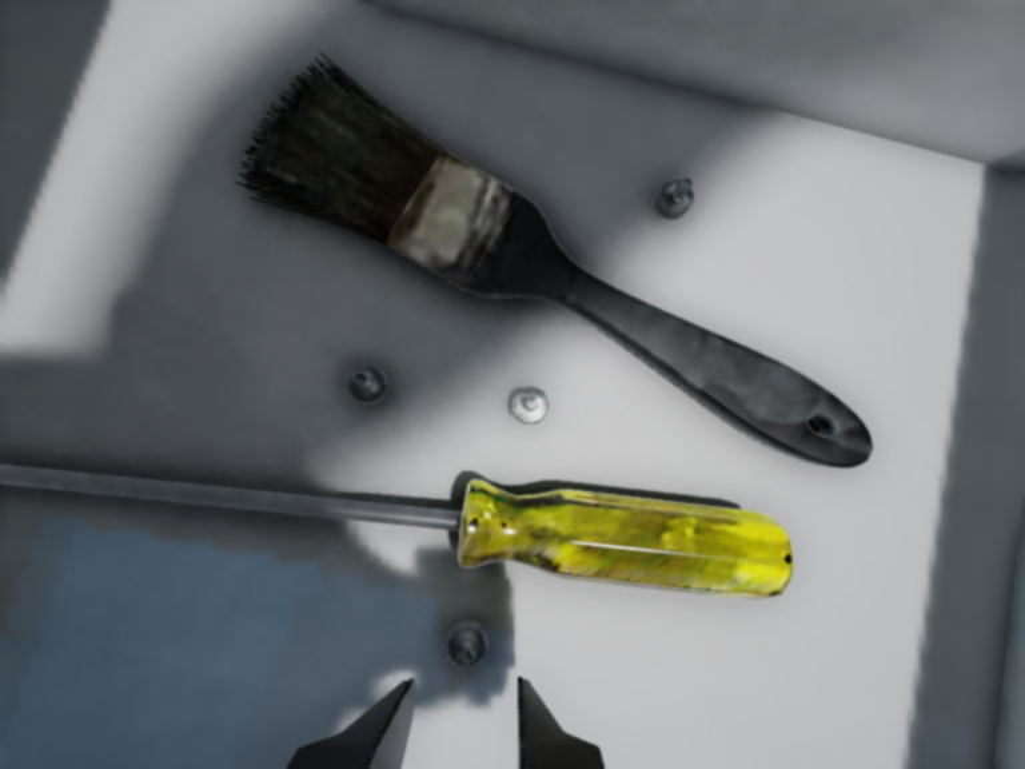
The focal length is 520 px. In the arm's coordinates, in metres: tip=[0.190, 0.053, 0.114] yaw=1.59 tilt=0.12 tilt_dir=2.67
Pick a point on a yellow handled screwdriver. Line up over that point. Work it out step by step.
Yellow handled screwdriver: pixel (716, 557)
Going straight down, the gripper lands at: (468, 655)
Error right in the image: about 0.061 m
Error up in the image: about 0.028 m
Image right, in the arm's axes = (cos(yaw), sin(yaw)) = (cos(1.59), sin(1.59)) = (-0.019, 1.000)
Image up, in the arm's axes = (-sin(yaw), cos(yaw)) = (-1.000, -0.019)
Move = error right * image right + error up * image up = 0.061 * (-0.019, 1.000) + 0.028 * (-1.000, -0.019) = (-0.029, 0.060) m
Goal = tip + move = (0.190, 0.053) + (-0.029, 0.060) = (0.161, 0.113) m
Length of the move = sqrt((-0.029)^2 + 0.060^2) = 0.067 m
Lined up already (within 0.02 m)? 0.067 >= 0.02, so no
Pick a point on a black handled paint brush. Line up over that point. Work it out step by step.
Black handled paint brush: pixel (314, 151)
Going straight down, the gripper lands at: (468, 655)
Error right in the image: about -0.046 m
Error up in the image: about 0.140 m
Image right, in the arm's axes = (cos(yaw), sin(yaw)) = (cos(1.59), sin(1.59)) = (-0.019, 1.000)
Image up, in the arm's axes = (-sin(yaw), cos(yaw)) = (-1.000, -0.019)
Move = error right * image right + error up * image up = -0.046 * (-0.019, 1.000) + 0.140 * (-1.000, -0.019) = (-0.139, -0.049) m
Goal = tip + move = (0.190, 0.053) + (-0.139, -0.049) = (0.051, 0.004) m
Length of the move = sqrt((-0.139)^2 + (-0.049)^2) = 0.147 m
Lined up already (within 0.02 m)? 0.147 >= 0.02, so no
